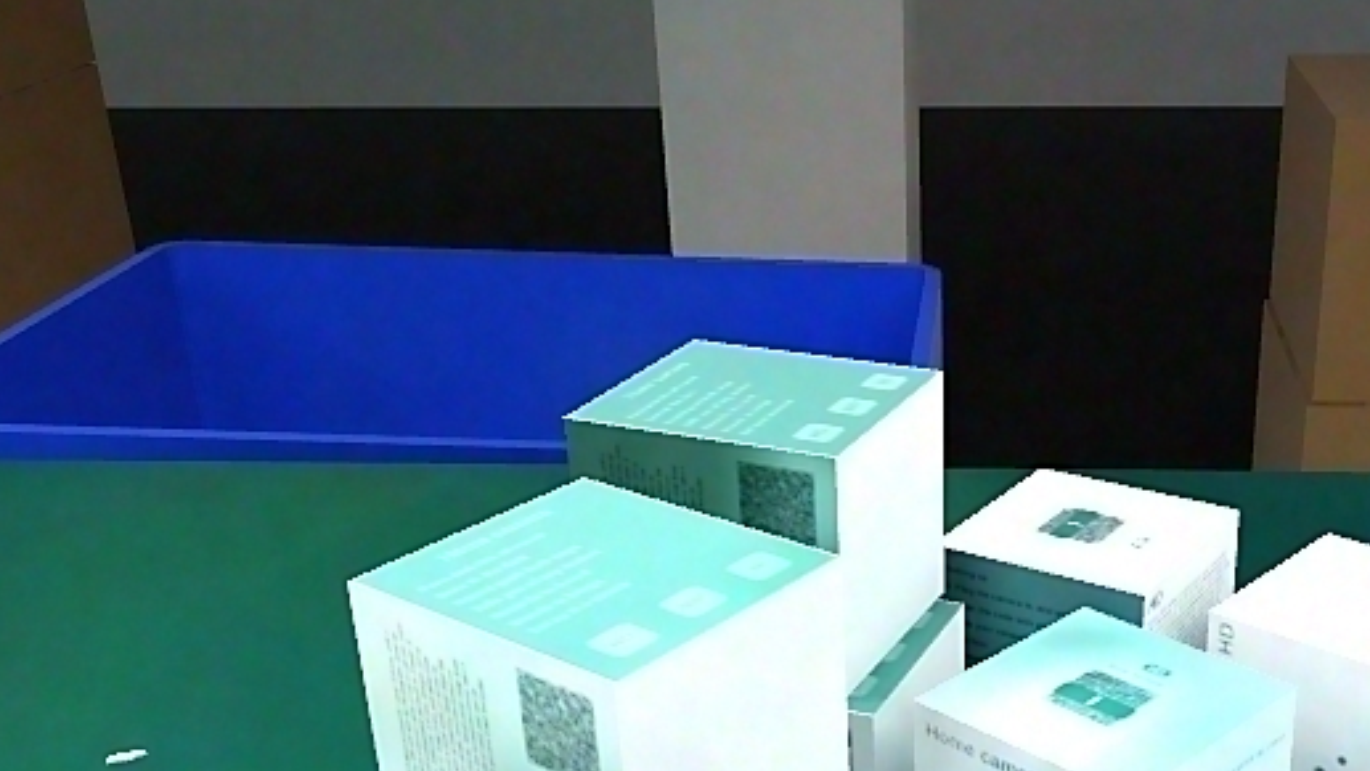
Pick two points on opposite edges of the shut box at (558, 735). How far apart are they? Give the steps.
Actual size ~ 13.1 cm
Edges: (378, 766), (845, 686)
Apparent size = sqrt((845 - 378)**2 + (766 - 686)**2) = 474 px
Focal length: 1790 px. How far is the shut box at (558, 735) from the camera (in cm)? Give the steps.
Distance from the camera = focal length * actual size / apparent size = 1790 * 13.1 / 474 = 49.5 cm
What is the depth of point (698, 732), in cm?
45.7
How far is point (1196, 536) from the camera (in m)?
0.676
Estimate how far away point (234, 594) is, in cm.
86.5
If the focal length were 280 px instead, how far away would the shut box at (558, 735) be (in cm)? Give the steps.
Distance from the camera = focal length * actual size / apparent size = 280 * 13.1 / 474 = 7.7 cm
